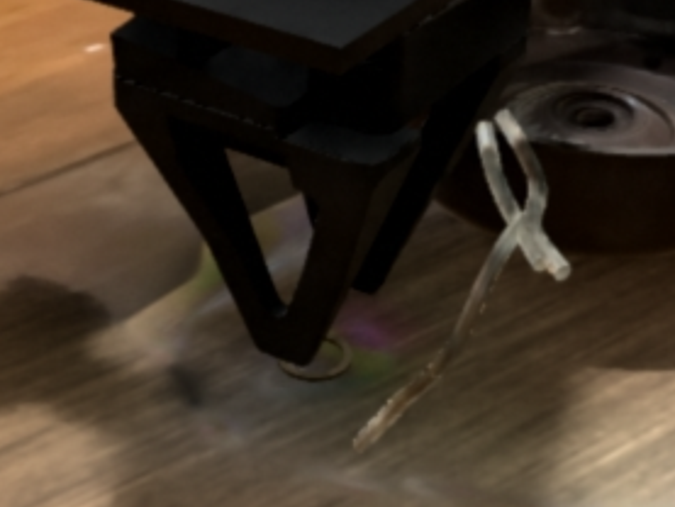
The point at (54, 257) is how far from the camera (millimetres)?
Roughly 463 millimeters.
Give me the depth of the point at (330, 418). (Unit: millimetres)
Roughly 410 millimeters.
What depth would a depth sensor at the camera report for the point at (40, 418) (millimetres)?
Roughly 408 millimeters.
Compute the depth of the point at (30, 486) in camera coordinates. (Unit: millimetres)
Roughly 388 millimeters.
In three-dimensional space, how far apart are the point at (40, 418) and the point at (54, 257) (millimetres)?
Roughly 68 millimeters.
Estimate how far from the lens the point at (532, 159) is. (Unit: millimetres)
Roughly 342 millimeters.
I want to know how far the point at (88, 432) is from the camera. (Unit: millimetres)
Roughly 404 millimeters.
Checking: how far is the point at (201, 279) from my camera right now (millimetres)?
Roughly 456 millimeters.
